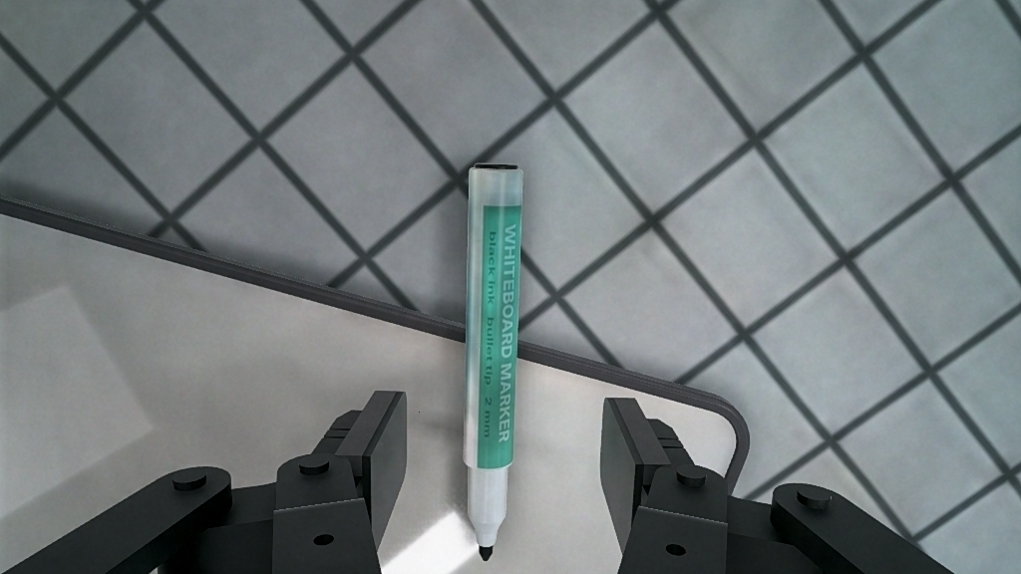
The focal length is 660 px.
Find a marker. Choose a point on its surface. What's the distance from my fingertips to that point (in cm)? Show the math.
Where the fingertips would meet: pixel (503, 440), depth: about 15.3 cm
Marker: pixel (497, 455), depth: about 19.3 cm
Forward = object depth - fingertip depth = 19.3 - 15.3 = 4.0 cm
Right of the fingertips: about -0.2 cm
Down from the fingertips: about 1.4 cm
Total distance = sqrt(forward^2 + right^2 + down^2) = sqrt(4.0^2 + (-0.2)^2 + 1.4^2) = 4.2 cm
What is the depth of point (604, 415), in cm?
15.3
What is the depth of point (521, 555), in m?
0.217
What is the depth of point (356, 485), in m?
0.116
